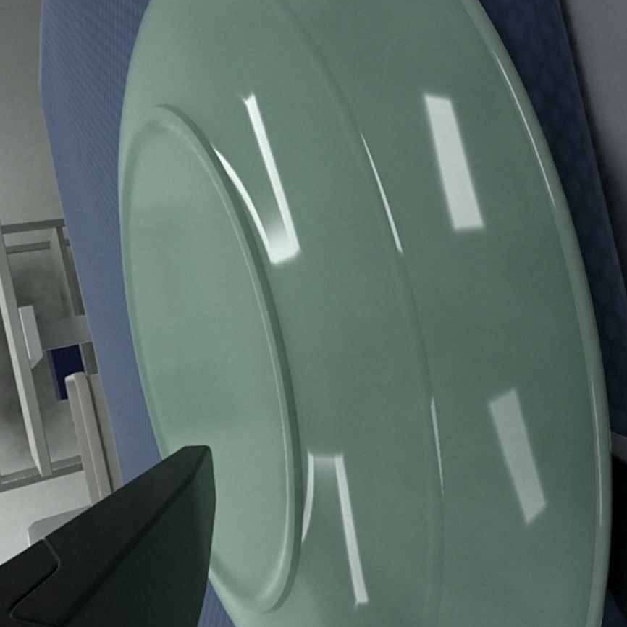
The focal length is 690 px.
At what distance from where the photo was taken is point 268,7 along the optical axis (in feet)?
0.35

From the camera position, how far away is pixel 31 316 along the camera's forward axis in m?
1.58

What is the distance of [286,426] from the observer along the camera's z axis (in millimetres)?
111

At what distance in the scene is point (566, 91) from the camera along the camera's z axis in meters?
0.12

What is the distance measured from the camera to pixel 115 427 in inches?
18.06

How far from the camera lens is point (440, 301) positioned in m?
0.09

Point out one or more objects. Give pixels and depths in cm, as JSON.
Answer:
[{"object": "desk", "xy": [32, 340], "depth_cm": 158.0}]

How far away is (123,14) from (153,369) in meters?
0.13

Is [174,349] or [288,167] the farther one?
[174,349]

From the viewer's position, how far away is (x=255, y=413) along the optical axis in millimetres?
127

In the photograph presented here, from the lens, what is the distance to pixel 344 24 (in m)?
0.10

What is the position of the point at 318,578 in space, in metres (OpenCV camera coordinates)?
(0.001, 0.045, 0.117)

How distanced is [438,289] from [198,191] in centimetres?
6.4

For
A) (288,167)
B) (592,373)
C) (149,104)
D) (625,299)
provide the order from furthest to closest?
(149,104) → (625,299) → (288,167) → (592,373)

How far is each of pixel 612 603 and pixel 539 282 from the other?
6.7cm

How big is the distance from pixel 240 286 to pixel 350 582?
0.05 m

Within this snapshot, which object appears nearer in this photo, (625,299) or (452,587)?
(452,587)

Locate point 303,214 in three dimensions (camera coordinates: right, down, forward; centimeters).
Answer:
(-0.2, -1.4, 10.0)
